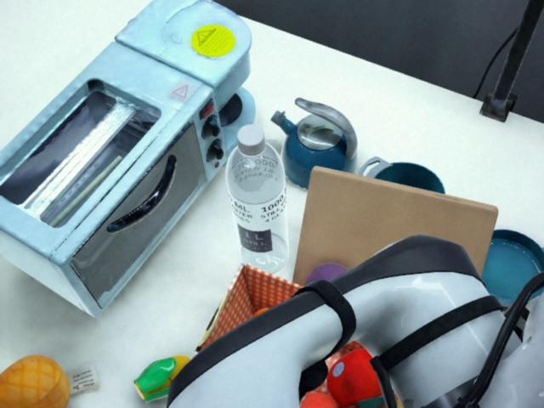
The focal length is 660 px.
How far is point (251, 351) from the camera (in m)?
0.36
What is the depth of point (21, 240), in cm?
78.4
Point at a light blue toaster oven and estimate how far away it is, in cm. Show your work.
Pixel: (184, 73)
Opposite edges: (20, 268), (234, 13)
Size in the image = √((234 − 20)² + (268 − 13)²) = 333 px
Physical size ≈ 46.4 cm
Distance = focal length × physical size ÷ size in the image = 660 × 46.4 ÷ 333 = 92.0 cm
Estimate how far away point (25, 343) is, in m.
0.93
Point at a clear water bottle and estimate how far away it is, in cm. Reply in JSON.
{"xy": [245, 176], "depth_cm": 76.0}
